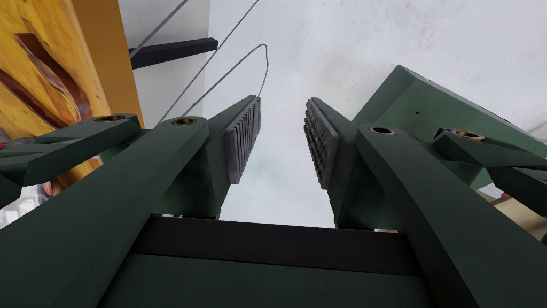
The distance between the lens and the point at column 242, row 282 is 16 mm.
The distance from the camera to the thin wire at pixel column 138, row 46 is 259 mm.
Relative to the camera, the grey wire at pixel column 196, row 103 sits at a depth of 468 mm.
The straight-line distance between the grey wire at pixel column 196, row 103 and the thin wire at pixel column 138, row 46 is 211 mm.
